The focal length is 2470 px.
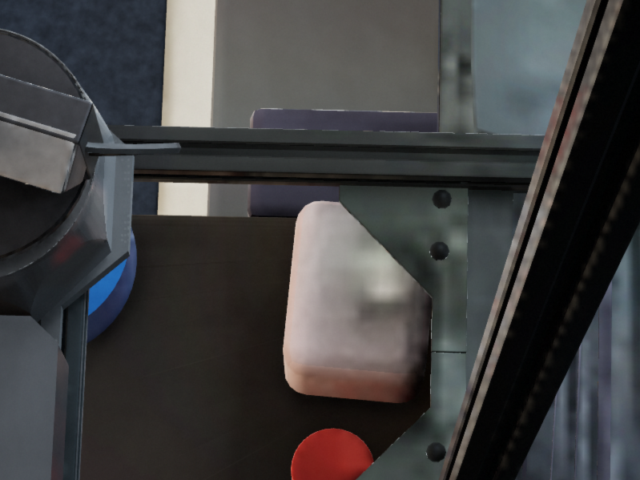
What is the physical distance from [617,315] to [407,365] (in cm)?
15.6

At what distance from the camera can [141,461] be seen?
124.2cm

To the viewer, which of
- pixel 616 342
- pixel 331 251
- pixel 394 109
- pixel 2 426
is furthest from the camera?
pixel 394 109

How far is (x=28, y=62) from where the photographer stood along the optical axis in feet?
3.20

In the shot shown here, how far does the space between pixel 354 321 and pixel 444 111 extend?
14.9 centimetres

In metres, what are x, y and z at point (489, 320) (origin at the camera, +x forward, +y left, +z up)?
(0.671, -0.046, -0.022)

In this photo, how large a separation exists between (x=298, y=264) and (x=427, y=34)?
504 millimetres

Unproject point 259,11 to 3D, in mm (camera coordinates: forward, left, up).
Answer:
(1678, 41, 155)

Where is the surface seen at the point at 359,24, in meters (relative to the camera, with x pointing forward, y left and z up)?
(1.675, -0.027, 0.146)

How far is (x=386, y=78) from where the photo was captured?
1.67 m

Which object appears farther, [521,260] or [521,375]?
[521,375]

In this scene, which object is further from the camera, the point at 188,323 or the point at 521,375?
the point at 188,323

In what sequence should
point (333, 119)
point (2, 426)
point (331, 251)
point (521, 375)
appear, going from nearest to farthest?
point (521, 375), point (2, 426), point (331, 251), point (333, 119)

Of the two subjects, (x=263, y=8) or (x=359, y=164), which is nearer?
(x=359, y=164)

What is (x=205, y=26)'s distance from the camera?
6.224ft

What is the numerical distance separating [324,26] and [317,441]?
1.812ft

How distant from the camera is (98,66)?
74.11 inches

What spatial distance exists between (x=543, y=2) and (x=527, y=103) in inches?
1.90

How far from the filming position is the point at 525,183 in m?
1.07

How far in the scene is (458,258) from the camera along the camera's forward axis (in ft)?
3.48

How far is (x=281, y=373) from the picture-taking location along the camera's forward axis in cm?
125.4

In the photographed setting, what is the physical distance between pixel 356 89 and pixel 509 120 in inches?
23.20

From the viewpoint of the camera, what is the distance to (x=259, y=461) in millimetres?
1242
